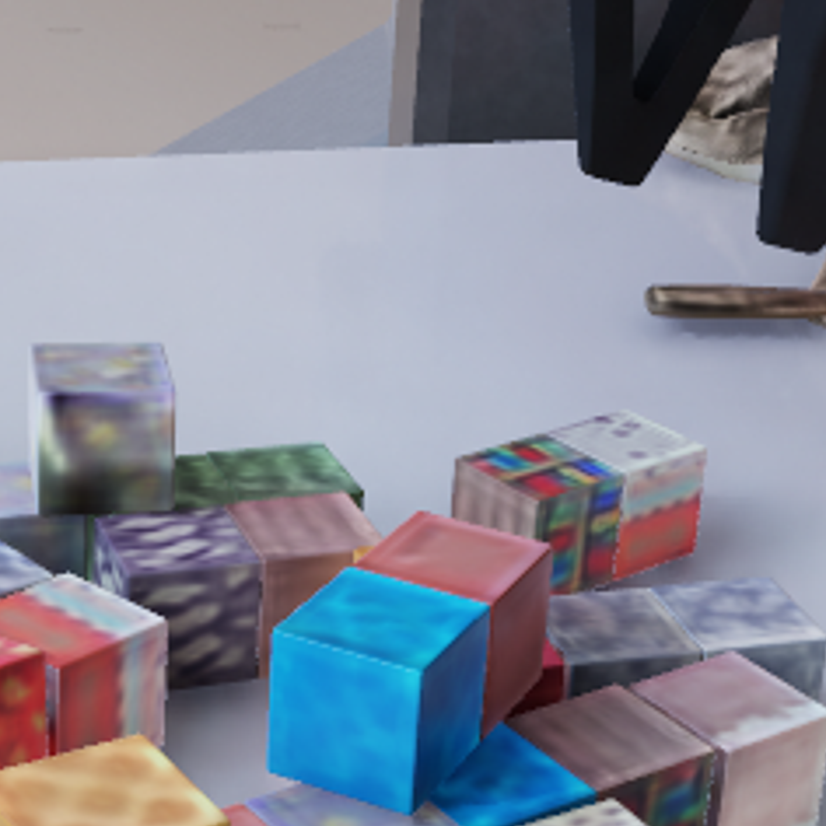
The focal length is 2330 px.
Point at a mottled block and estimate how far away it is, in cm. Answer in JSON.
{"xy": [99, 390], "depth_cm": 34.1}
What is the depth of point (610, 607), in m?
0.34
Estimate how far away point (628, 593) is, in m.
0.34
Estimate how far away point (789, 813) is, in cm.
31.6
